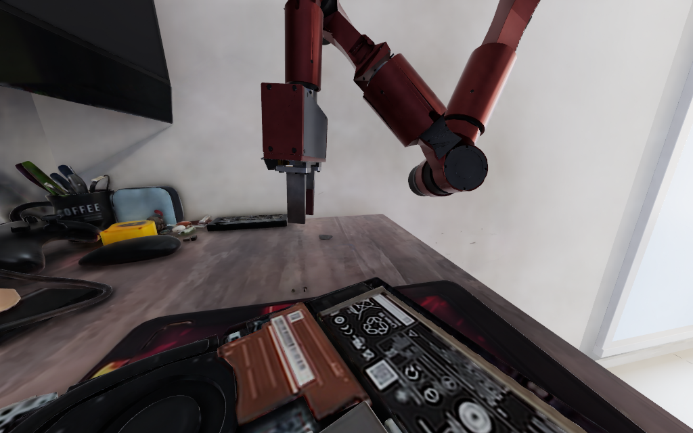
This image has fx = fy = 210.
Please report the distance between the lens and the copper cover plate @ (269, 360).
130 mm
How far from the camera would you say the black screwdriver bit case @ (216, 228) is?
446 mm
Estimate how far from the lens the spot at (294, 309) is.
175 mm
